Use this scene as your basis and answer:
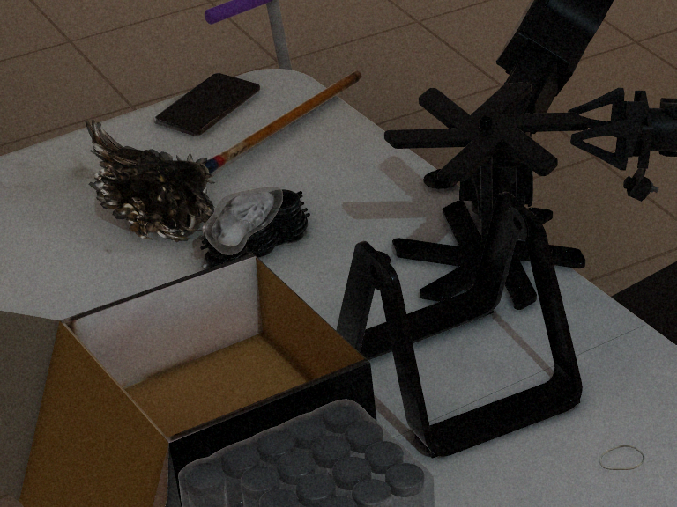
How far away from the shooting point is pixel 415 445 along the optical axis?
2.37m

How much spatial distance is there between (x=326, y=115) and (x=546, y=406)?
2.615 ft

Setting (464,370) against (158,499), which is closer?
(158,499)

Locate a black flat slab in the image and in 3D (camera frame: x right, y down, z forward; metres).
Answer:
[219, 94], at (-0.186, -0.249, 3.090)

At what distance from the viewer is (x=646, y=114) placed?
2.56 m

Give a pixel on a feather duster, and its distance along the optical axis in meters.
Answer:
(125, 181), 2.755 meters

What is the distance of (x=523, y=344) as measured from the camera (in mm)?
2529

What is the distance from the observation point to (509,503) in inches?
89.69

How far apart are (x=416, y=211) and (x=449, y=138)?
0.25 m

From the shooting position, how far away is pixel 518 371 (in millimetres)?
2482

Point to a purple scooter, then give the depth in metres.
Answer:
[281,55], 3.674 metres

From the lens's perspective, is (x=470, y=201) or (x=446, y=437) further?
(x=470, y=201)

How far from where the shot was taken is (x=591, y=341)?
2.53 m

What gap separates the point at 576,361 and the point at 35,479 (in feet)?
2.28

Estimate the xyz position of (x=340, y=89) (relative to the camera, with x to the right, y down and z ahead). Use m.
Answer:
(0.003, -0.257, 3.079)

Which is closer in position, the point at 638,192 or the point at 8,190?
the point at 638,192

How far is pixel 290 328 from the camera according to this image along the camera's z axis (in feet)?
8.14

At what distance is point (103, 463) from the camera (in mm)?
2311

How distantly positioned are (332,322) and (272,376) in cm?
14.0

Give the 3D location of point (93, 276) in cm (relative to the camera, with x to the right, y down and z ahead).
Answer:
(-33.5, 3.2, 270.3)
